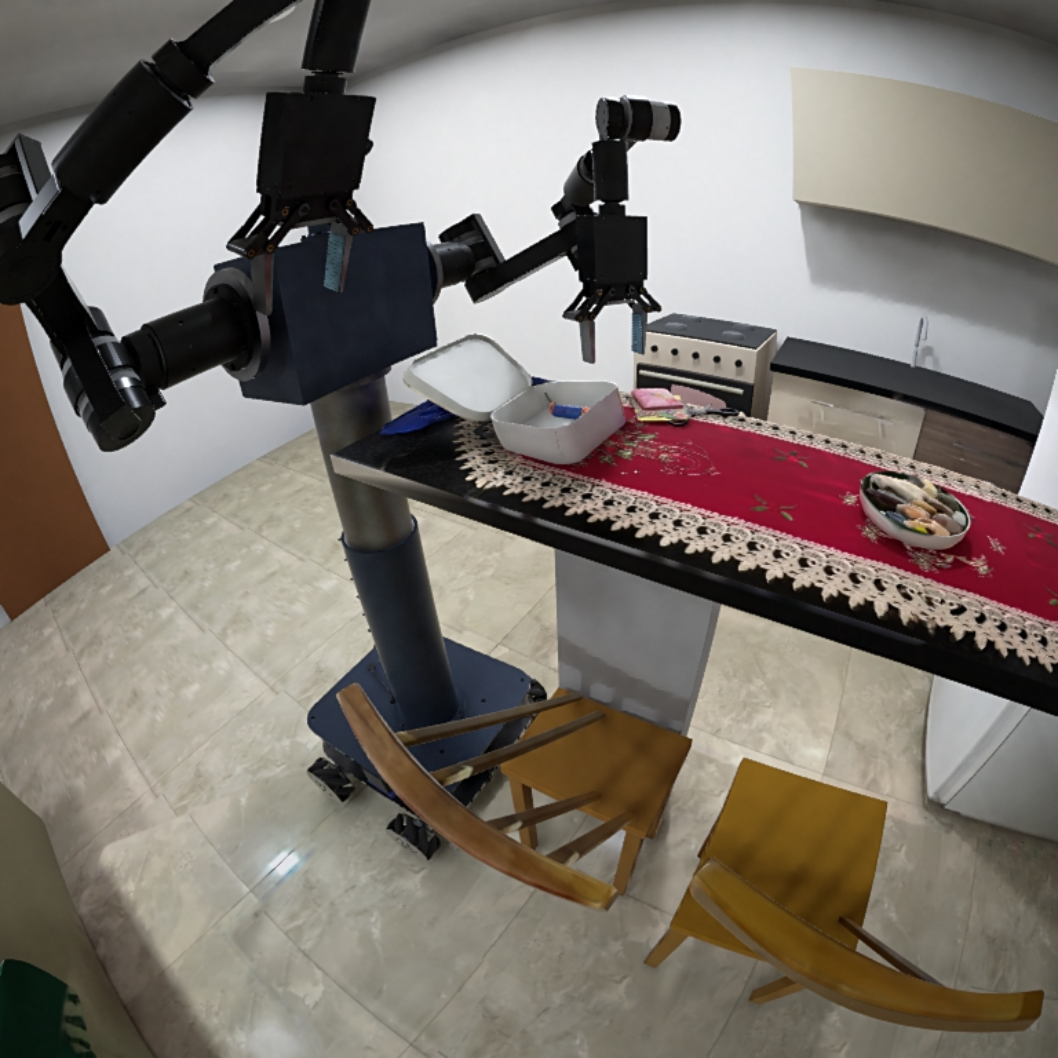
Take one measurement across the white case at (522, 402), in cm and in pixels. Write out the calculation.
Actual span ≈ 29.5 cm
Edge pixels: (411, 361), (611, 435)
Apparent span = √((611 − 411)² + (435 − 361)²) = 213 px
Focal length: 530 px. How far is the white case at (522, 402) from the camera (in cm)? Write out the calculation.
Distance = focal length × actual span ÷ apparent span = 530 × 29.5 ÷ 213 = 73.4 cm
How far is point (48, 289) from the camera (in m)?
0.338
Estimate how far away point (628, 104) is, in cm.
51.0
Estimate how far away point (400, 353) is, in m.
0.816
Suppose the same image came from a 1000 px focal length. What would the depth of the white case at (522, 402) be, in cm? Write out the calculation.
Distance = focal length × actual span ÷ apparent span = 1000 × 29.5 ÷ 213 = 138.5 cm
